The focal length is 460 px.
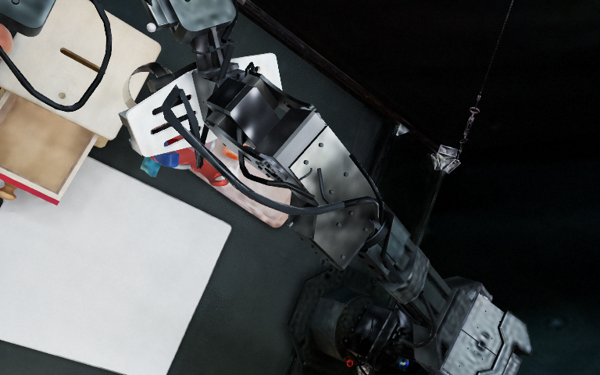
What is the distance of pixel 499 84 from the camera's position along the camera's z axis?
759mm

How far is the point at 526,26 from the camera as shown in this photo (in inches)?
24.39

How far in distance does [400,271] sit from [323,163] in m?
0.14

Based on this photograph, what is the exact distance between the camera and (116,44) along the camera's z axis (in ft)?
1.97

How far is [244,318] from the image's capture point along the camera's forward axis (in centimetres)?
80.9

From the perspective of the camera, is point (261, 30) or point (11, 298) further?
point (261, 30)

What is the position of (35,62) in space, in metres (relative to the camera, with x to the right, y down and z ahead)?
(-0.319, -0.151, 0.555)

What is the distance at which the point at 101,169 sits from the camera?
27.15 inches

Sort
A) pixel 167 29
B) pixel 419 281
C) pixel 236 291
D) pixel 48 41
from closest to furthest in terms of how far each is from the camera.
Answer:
pixel 419 281
pixel 48 41
pixel 167 29
pixel 236 291

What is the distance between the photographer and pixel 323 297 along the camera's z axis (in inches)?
33.46

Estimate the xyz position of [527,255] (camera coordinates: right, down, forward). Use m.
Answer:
(0.393, 0.117, 0.794)

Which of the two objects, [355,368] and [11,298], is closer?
[11,298]

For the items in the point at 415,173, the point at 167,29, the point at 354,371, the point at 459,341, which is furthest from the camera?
the point at 415,173

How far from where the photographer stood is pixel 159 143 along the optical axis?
38.9cm

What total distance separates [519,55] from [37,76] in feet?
2.15

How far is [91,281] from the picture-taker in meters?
0.68

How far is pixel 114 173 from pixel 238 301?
301mm

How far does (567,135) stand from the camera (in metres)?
0.82

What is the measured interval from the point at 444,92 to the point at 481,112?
0.08 meters

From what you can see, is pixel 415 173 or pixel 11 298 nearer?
pixel 11 298

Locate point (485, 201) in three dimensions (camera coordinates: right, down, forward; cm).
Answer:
(37.3, 2.9, 92.6)

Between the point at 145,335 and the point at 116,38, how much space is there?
0.44 metres

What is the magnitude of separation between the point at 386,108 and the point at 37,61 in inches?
25.23
